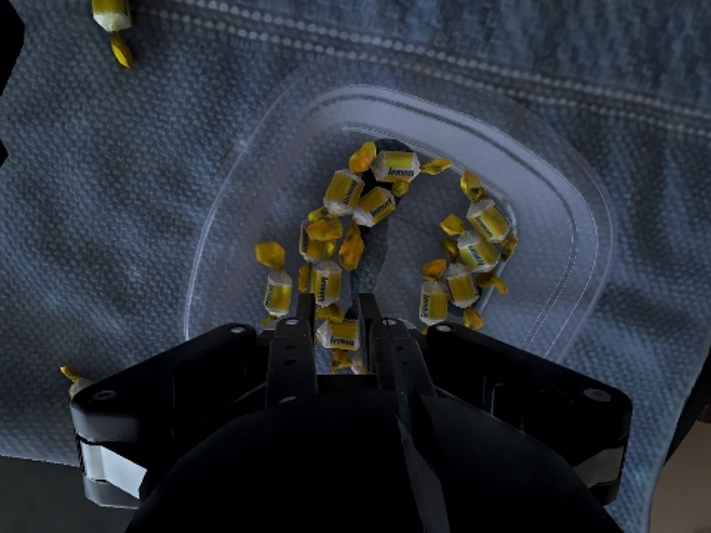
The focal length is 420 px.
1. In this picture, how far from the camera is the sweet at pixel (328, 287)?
8.8 in.
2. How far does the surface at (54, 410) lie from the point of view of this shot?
9.2 in.
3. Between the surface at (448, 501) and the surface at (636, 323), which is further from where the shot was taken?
The surface at (636, 323).
